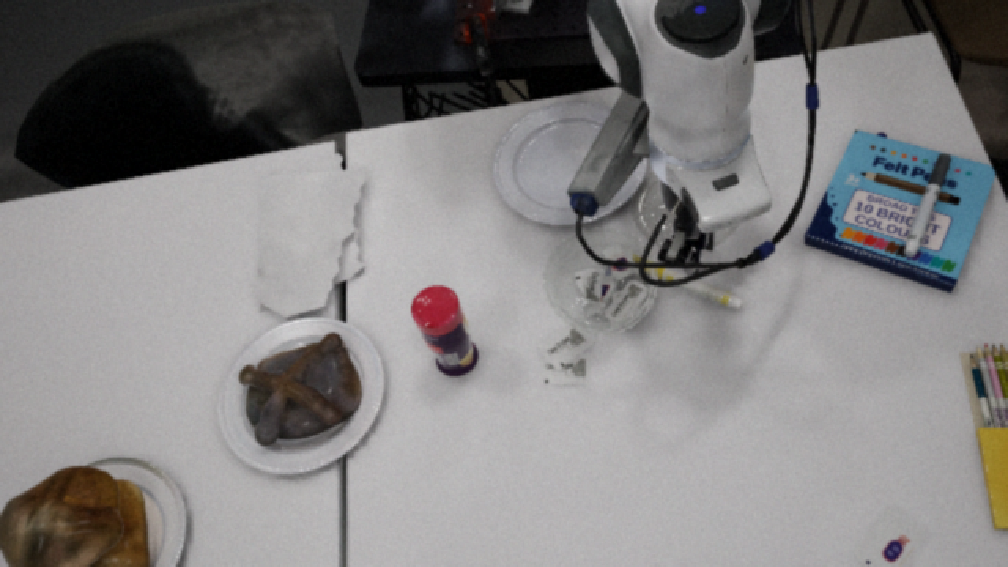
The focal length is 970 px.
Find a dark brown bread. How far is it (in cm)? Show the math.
Location: (292, 408)
Edge pixels: (245, 413), (355, 371)
Apparent span = sqrt((355 - 245)**2 + (413 - 371)**2) = 118 px
Physical span ~ 12.7 cm
Distance from the camera = focal length * physical span / apparent span = 970 * 12.7 / 118 = 104.4 cm
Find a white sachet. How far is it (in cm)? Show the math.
Location: (580, 374)
Edge pixels: (540, 370), (590, 368)
Apparent span = sqrt((590 - 540)**2 + (370 - 368)**2) = 50 px
Physical span ~ 5.4 cm
Distance from the camera = focal length * physical span / apparent span = 970 * 5.4 / 50 = 104.8 cm
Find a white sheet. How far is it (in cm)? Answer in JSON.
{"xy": [289, 262], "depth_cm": 118.0}
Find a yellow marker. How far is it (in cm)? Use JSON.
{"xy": [730, 301], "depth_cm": 105.2}
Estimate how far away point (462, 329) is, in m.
1.001
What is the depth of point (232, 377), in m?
1.103
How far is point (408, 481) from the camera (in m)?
1.017
